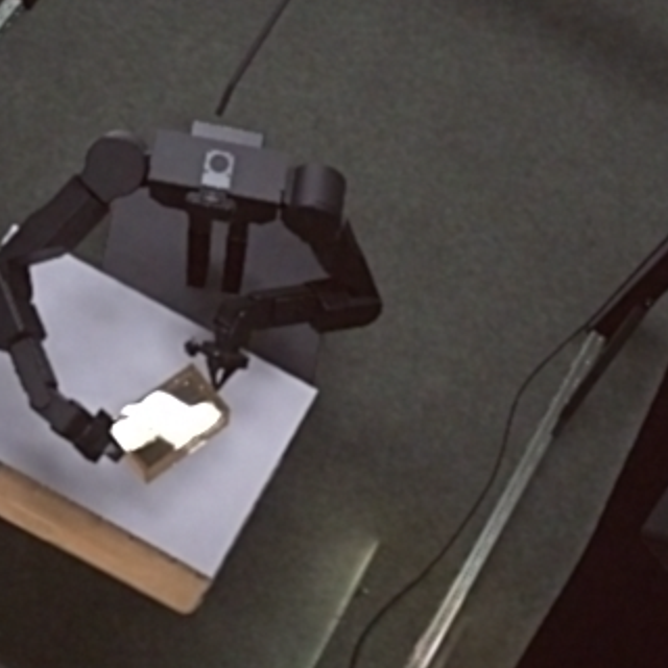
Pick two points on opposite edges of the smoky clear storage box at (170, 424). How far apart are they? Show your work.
Physical size ~ 16.4 cm
Opposite edges: (147, 392), (191, 452)
Apparent size = sqrt((191 - 147)**2 + (452 - 392)**2) = 74 px
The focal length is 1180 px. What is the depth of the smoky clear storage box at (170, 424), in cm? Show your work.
Depth = focal length * physical size / apparent size = 1180 * 16.4 / 74 = 261.5 cm
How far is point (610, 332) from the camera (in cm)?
340.6
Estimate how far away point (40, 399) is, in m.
2.370
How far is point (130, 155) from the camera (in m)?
2.302
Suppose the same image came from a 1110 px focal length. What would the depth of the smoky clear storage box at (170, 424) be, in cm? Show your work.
Depth = focal length * physical size / apparent size = 1110 * 16.4 / 74 = 246.0 cm
